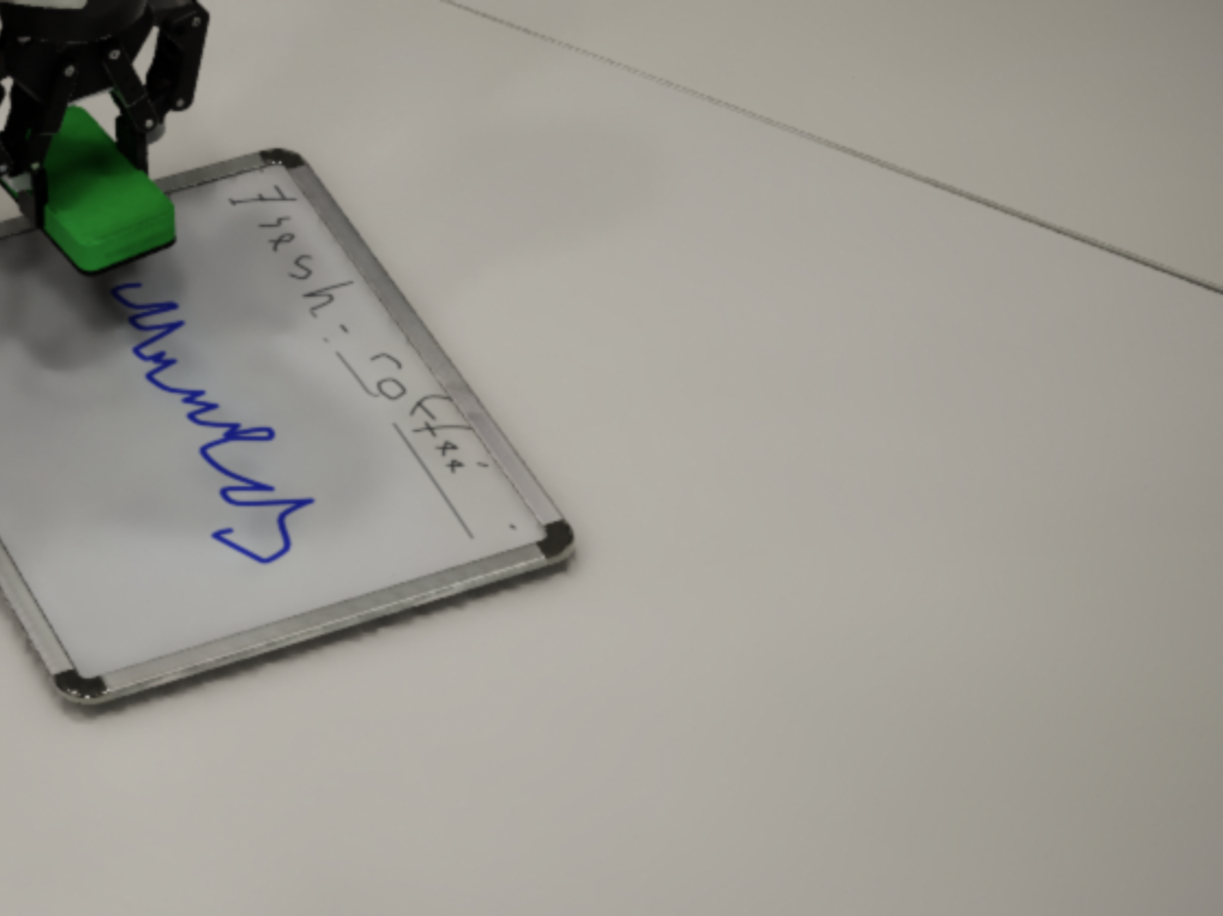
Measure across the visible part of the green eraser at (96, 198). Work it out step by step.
True size ~ 6.1 cm
Edge pixels: (50, 242), (132, 164)
Apparent size = sqrt((132 - 50)**2 + (242 - 164)**2) = 113 px
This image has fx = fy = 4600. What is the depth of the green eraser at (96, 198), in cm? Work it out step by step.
Depth = focal length * true size / apparent size = 4600 * 6.1 / 113 = 248.3 cm
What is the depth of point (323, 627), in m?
2.198
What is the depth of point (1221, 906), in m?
2.077
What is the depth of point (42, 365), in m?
2.352
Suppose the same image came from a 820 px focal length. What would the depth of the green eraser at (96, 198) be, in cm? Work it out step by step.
Depth = focal length * true size / apparent size = 820 * 6.1 / 113 = 44.3 cm
